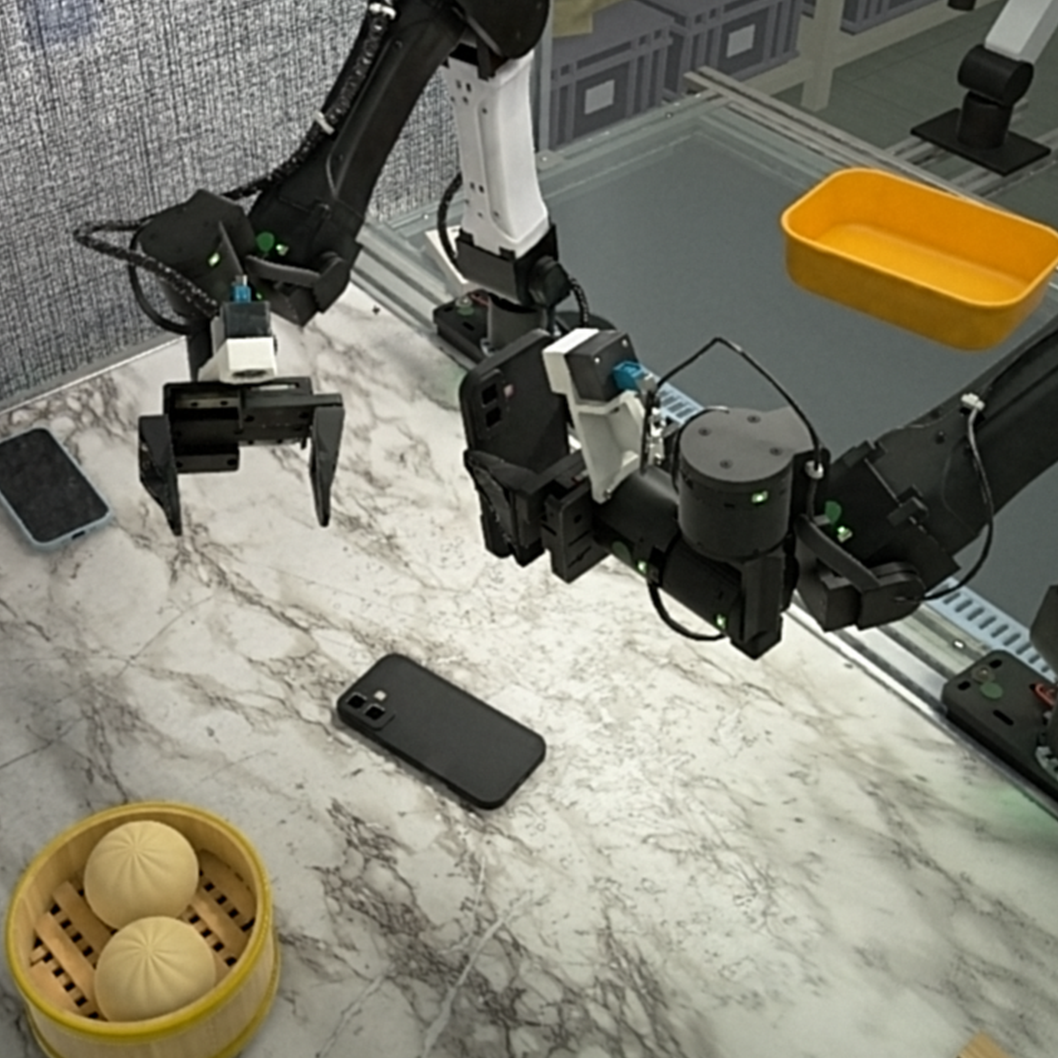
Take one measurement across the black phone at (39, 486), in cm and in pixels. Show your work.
True size ≈ 7.2 cm
Edge pixels: (10, 507), (73, 462)
Size in pixels = √((73 - 10)² + (507 - 462)²) = 77 px
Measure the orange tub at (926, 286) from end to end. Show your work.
True size ≈ 25.1 cm
Edge pixels: (782, 214), (1040, 300)
Size in pixels = √((1040 - 782)² + (300 - 214)²) = 272 px
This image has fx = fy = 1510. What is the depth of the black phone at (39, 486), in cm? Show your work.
Distance = focal length × true size / size in pixels = 1510 × 7.2 / 77 = 141.2 cm
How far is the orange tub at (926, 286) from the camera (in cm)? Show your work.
Distance = focal length × true size / size in pixels = 1510 × 25.1 / 272 = 139.3 cm
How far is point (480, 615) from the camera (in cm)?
118.8
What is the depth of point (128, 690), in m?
1.148
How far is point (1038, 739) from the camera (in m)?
1.032
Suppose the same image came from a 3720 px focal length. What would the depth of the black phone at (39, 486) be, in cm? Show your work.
Distance = focal length × true size / size in pixels = 3720 × 7.2 / 77 = 347.8 cm
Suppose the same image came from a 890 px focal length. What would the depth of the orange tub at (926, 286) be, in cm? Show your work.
Distance = focal length × true size / size in pixels = 890 × 25.1 / 272 = 82.1 cm
